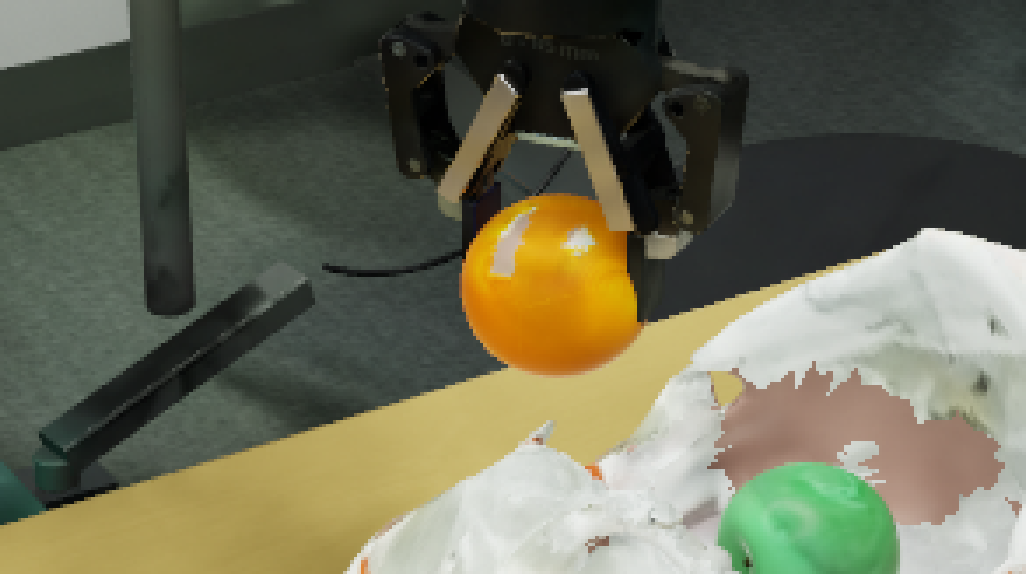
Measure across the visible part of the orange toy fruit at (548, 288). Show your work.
Real size ≈ 6.9 cm
Endpoints: (528, 200), (569, 377)
Size in the image = √((569 − 528)² + (377 − 200)²) = 182 px
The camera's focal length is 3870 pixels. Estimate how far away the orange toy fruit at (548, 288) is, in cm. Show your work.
Distance = focal length × real size / size in the image = 3870 × 6.9 / 182 = 146.7 cm
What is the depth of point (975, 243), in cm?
165.2
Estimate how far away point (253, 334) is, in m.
2.03
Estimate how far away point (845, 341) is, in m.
1.74
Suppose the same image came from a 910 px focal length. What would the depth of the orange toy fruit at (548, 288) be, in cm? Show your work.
Distance = focal length × real size / size in the image = 910 × 6.9 / 182 = 34.5 cm
